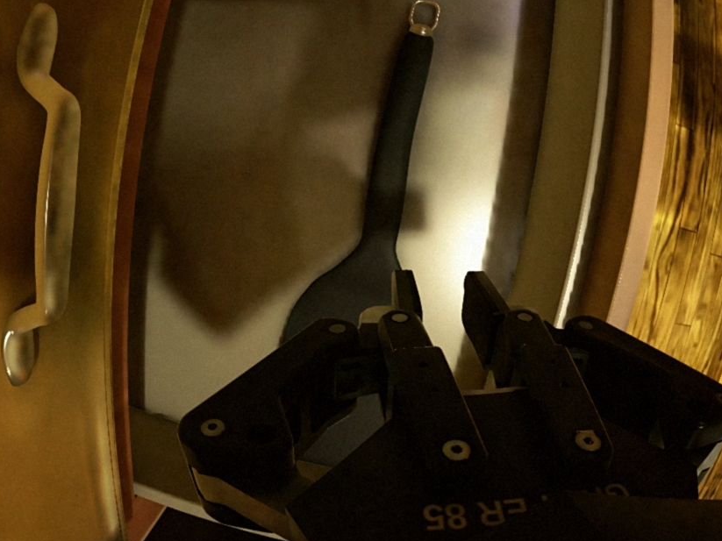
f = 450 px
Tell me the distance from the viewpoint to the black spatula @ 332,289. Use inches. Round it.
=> 12 inches
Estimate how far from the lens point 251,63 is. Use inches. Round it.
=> 11 inches
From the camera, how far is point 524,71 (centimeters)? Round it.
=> 28 centimeters
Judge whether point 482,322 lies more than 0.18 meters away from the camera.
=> no
